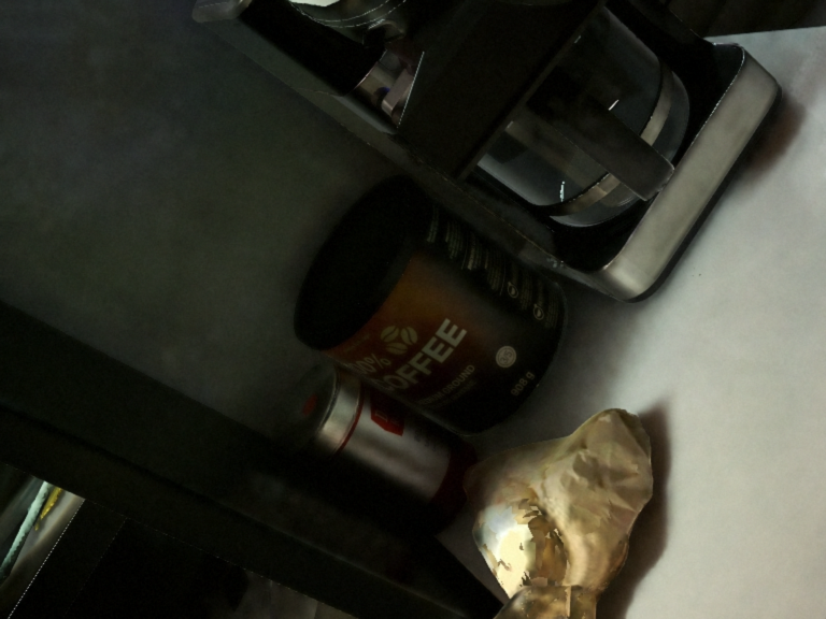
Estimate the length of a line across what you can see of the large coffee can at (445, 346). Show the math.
Physical size ≈ 14.7 cm
Edge pixels: (409, 403), (508, 249)
Size in pixels = √((508 - 409)² + (403 - 249)²) = 183 px
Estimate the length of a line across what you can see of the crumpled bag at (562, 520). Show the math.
Physical size ≈ 11.8 cm
Edge pixels: (474, 539), (646, 504)
Size in pixels = √((646 - 474)² + (539 - 504)²) = 176 px
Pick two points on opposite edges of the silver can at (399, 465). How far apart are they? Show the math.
Physical size ≈ 8.4 cm
Edge pixels: (375, 511), (426, 416)
Size in pixels = √((426 - 375)² + (511 - 416)²) = 108 px
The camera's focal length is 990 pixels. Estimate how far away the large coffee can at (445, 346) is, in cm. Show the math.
Distance from the camera = focal length × physical size / size in pixels = 990 × 14.7 / 183 = 79.5 cm
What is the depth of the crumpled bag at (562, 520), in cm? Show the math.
Distance from the camera = focal length × physical size / size in pixels = 990 × 11.8 / 176 = 66.4 cm
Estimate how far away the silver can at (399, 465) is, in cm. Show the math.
Distance from the camera = focal length × physical size / size in pixels = 990 × 8.4 / 108 = 77.0 cm
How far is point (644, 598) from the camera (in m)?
0.59
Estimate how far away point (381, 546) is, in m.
0.72
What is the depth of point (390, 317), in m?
0.73
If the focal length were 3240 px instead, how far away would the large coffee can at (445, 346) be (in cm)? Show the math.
Distance from the camera = focal length × physical size / size in pixels = 3240 × 14.7 / 183 = 260.3 cm
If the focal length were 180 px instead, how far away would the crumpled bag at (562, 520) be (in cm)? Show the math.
Distance from the camera = focal length × physical size / size in pixels = 180 × 11.8 / 176 = 12.1 cm
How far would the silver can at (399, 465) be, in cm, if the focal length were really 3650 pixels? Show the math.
Distance from the camera = focal length × physical size / size in pixels = 3650 × 8.4 / 108 = 283.9 cm
